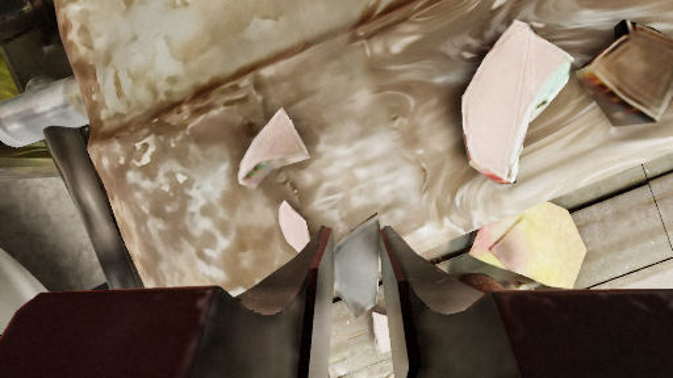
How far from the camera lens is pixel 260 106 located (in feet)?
0.594

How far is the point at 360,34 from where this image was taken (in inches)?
7.07

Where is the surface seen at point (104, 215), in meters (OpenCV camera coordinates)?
(-0.264, 0.031, 0.395)

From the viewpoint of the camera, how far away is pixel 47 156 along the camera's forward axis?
34.53 inches

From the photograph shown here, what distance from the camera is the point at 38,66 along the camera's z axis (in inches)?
16.08

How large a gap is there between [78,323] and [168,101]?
0.619 ft

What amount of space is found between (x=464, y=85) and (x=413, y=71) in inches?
1.05

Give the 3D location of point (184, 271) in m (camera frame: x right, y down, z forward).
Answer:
(-0.084, 0.046, 0.193)

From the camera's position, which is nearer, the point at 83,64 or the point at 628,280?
the point at 83,64

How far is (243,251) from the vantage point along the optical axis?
186 millimetres

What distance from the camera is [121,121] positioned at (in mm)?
199

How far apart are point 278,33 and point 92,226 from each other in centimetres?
33.3

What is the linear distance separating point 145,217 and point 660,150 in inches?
10.94

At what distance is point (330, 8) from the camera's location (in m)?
0.198

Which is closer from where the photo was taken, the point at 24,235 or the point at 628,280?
the point at 628,280

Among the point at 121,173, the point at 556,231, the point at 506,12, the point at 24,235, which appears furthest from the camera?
the point at 24,235

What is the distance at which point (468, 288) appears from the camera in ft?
0.256
